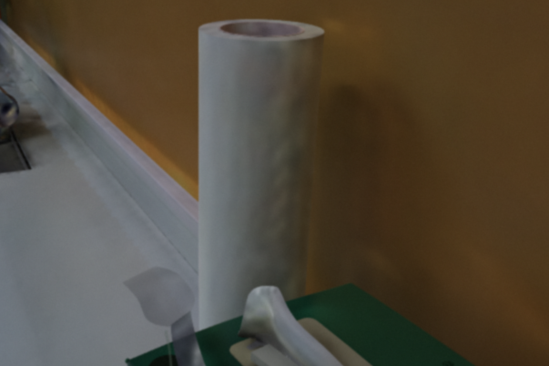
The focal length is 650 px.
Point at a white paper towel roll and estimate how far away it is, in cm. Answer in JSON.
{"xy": [239, 188], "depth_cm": 30.0}
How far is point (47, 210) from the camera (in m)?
0.631
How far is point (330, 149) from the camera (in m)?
0.372
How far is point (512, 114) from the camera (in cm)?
25.2
